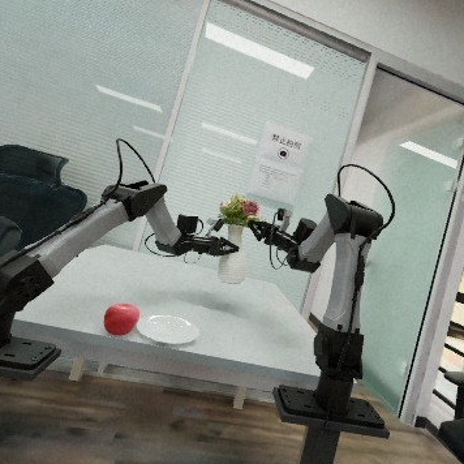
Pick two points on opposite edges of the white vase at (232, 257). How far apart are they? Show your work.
Real span: about 20.2 cm
Edge pixels: (232, 225), (232, 284)
Span in the image = 284 - 225 = 59 px
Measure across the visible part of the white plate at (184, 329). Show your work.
Real span: about 15.0 cm
Edge pixels: (138, 329), (197, 329)
Span in the image = 197 - 138 = 59 px
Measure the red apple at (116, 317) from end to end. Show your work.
Real span: about 7.0 cm
Edge pixels: (104, 315), (136, 322)
Span in the image = sqrt((136 - 104)^2 + (322 - 315)^2) = 33 px
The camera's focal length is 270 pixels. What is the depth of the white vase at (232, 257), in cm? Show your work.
Depth = focal length * real span / span in the image = 270 * 20.2 / 59 = 92.4 cm
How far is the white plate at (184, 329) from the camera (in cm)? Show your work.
Depth = focal length * real span / span in the image = 270 * 15.0 / 59 = 68.6 cm
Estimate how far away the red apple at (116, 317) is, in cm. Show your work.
Depth = focal length * real span / span in the image = 270 * 7.0 / 33 = 57.3 cm
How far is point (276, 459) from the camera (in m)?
1.321
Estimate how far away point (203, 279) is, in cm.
133.6
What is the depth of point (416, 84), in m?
1.953
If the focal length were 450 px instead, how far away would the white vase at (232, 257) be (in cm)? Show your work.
Depth = focal length * real span / span in the image = 450 * 20.2 / 59 = 154.1 cm
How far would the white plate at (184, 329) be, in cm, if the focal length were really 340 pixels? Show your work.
Depth = focal length * real span / span in the image = 340 * 15.0 / 59 = 86.4 cm
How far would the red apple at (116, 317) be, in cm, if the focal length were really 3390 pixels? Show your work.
Depth = focal length * real span / span in the image = 3390 * 7.0 / 33 = 719.1 cm
